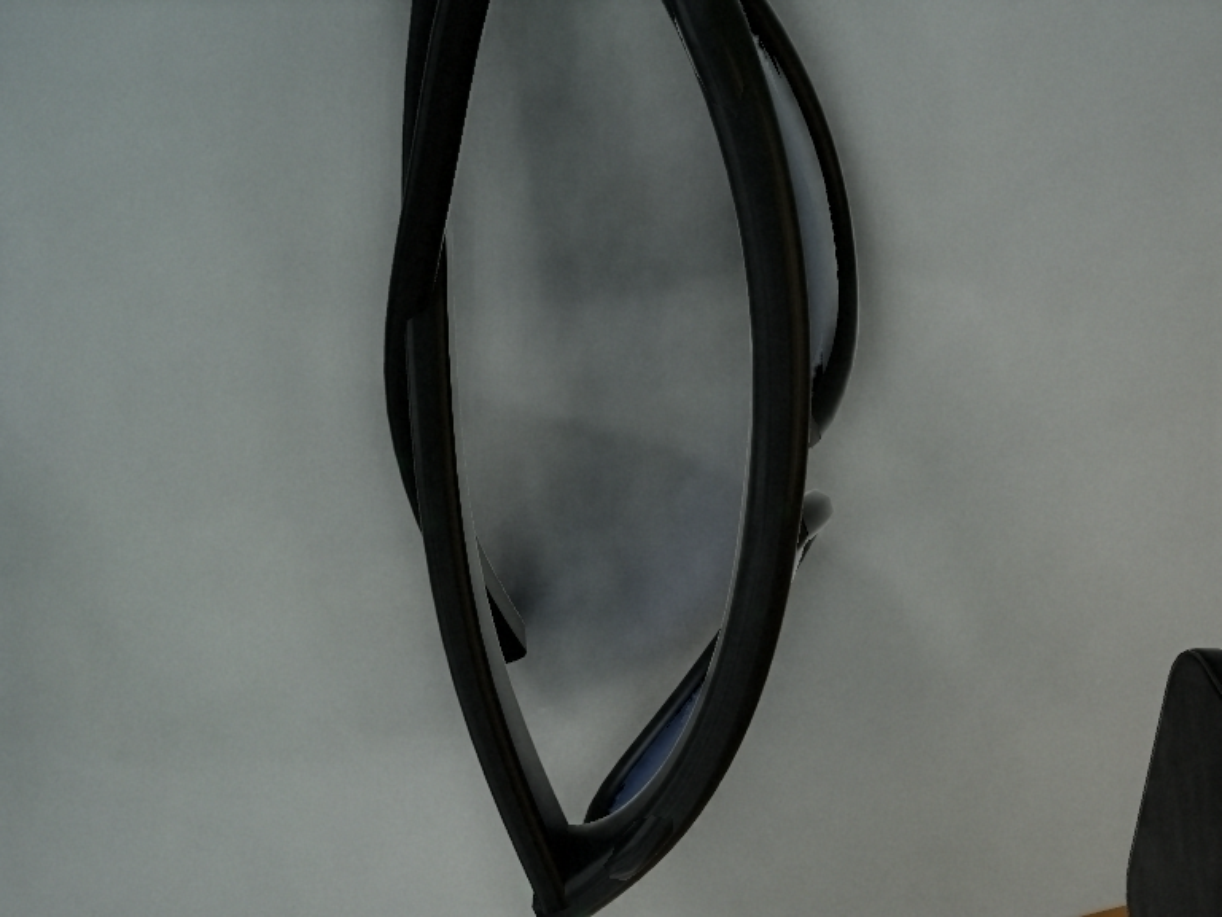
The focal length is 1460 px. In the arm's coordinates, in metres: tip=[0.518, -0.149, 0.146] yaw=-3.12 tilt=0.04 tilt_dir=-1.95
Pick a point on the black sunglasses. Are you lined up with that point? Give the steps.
Black sunglasses: pixel (801, 145)
Where the gripper would land: (569, 236)
Error right in the image ≈ 0.026 m
Error up in the image ≈ 0.016 m
Image right, in the arm's axes = (cos(yaw), sin(yaw)) = (cos(-3.12), sin(-3.12)) = (-1.000, -0.022)
Image up, in the arm's axes = (-sin(yaw), cos(yaw)) = (0.022, -1.000)
Move = error right · image right + error up · image up = 0.026 · (-1.000, -0.022) + 0.016 · (0.022, -1.000) = (-0.026, -0.017) m
Goal = tip + move = (0.518, -0.149) + (-0.026, -0.017) = (0.492, -0.166) m
Distance to move = √((-0.026)² + (-0.017)²) = 0.031 m
Lined up (within 0.02 m)? 0.031 ≥ 0.02, so no
